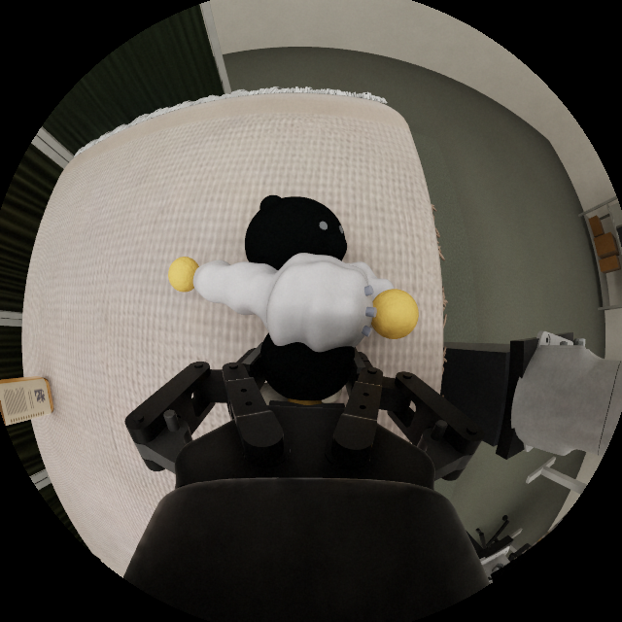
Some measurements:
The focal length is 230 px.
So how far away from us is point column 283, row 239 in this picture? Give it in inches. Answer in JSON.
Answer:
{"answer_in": 5.1}
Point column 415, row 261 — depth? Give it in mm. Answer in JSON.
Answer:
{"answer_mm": 204}
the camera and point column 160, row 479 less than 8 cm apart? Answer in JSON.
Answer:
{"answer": false}
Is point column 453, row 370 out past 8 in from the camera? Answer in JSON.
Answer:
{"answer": true}
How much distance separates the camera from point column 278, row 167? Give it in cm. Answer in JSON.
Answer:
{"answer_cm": 20.9}
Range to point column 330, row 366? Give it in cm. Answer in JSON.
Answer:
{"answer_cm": 11.4}
